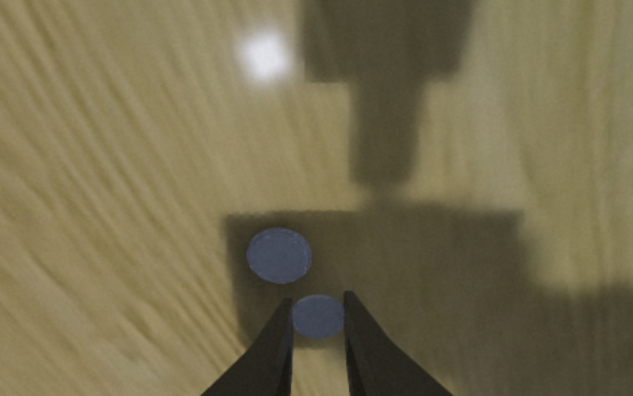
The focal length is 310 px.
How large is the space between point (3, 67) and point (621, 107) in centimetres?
19.6

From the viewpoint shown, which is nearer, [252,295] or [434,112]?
[434,112]

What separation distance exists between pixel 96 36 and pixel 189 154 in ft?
0.14

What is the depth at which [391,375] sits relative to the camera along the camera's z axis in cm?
6.2

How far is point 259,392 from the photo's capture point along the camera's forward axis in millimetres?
61

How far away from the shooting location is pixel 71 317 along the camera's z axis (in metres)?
0.14

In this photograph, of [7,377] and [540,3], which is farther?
[7,377]

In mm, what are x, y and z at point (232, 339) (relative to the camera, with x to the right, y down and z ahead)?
(-40, 66, 145)

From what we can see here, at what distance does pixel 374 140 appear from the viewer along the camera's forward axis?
105mm

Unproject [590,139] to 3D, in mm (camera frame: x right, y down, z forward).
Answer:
(90, -20, 106)

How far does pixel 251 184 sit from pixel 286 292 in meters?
0.05

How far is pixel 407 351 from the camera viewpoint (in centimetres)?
14.9

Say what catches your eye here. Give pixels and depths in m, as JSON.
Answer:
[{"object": "round grey disc", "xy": [322, 317], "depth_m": 0.111}]

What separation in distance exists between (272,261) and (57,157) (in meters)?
0.09

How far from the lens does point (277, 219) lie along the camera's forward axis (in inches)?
4.64

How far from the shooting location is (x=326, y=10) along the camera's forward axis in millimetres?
89

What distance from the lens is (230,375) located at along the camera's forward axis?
66mm
